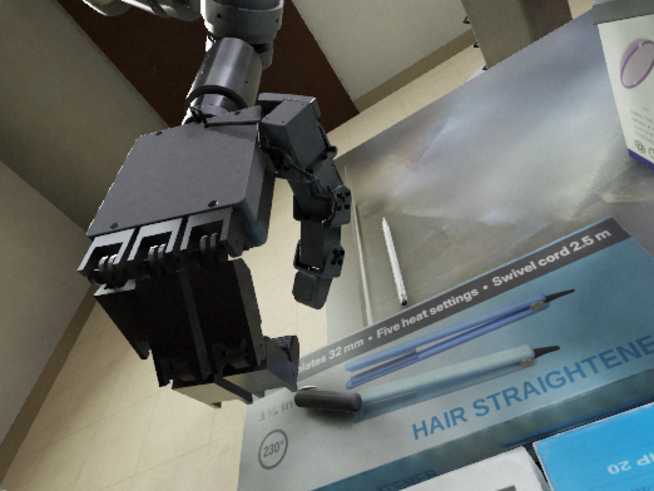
Measured from the camera, is the pen at x=387, y=236 farther than the surface at x=538, y=306? Yes or no? yes
Can you tell how far the surface at x=394, y=193 is from the camera? (Unit: centimetres) Roughly is fine. Digits only. 56
Distance of the surface at x=584, y=43 from the lens? (Unit: centimetres) Roughly is fine. Digits only. 55
Of the surface at x=528, y=274 and the surface at x=470, y=252, which lies nearer to the camera? surface at x=528, y=274
How far from the camera would you say the surface at x=130, y=269 is? (Unit: centimetres) Roughly is fine. Digits only. 24
Tell me the distance from the viewpoint to the surface at x=130, y=1. (Unit: centimetres) Roughly is fine. Digits only. 43
